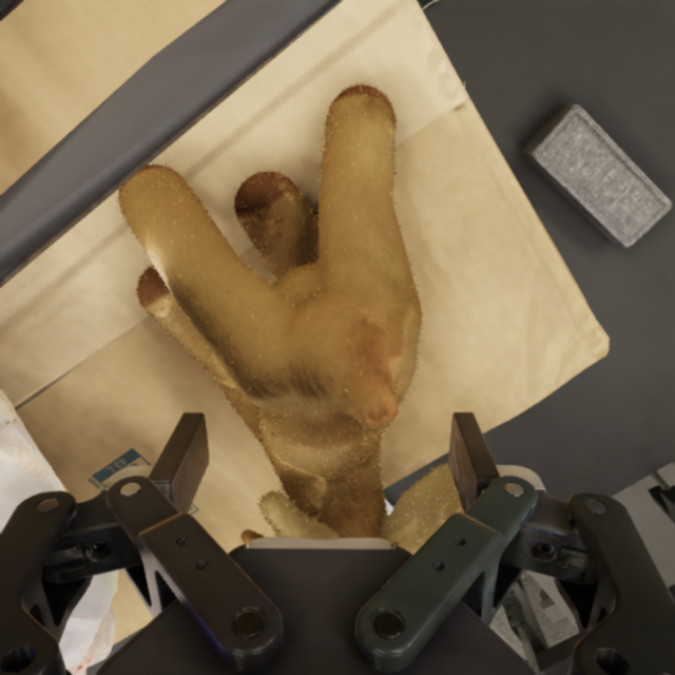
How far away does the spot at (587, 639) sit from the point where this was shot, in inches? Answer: Roughly 4.0 in from the viewpoint.
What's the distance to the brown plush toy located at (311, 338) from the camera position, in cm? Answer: Roughly 15.6 cm.
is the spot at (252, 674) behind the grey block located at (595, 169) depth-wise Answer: no
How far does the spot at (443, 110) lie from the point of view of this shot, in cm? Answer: The camera is 20.8 cm from the spot at (443, 110).
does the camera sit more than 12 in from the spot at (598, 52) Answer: yes
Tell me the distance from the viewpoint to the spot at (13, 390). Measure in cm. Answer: The spot at (13, 390) sits about 25.7 cm away.
